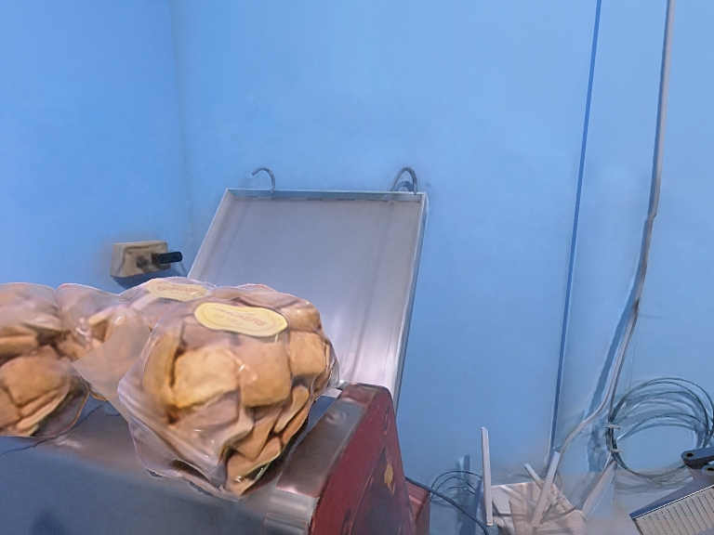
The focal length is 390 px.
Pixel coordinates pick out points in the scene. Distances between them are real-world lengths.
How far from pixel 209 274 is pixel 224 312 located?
2.010 feet

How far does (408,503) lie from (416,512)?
13.8 centimetres

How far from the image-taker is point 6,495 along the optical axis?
1.045 feet

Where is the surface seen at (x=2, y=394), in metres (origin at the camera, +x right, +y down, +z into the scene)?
(-0.249, 0.089, 0.275)

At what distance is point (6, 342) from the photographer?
27.5cm

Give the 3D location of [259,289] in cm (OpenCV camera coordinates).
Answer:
(-8.5, 1.9, 34.2)

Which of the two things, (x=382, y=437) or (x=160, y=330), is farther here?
(x=382, y=437)

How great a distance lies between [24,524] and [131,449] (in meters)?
0.129

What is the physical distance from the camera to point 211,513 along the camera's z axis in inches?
9.72

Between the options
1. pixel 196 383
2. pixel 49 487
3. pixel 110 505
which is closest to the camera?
pixel 196 383

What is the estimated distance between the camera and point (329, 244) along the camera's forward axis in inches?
31.26

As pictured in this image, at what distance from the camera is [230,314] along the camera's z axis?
0.863ft

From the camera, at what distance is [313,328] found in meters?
0.295

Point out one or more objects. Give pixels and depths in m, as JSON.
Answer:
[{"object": "big snack bag", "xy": [232, 365], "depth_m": 0.224}, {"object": "beige wall electrical box", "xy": [129, 255], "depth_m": 0.881}]

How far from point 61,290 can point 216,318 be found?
6.53 inches

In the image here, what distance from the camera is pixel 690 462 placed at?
0.284 meters

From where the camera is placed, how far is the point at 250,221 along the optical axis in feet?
2.906

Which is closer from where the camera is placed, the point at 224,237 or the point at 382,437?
the point at 382,437
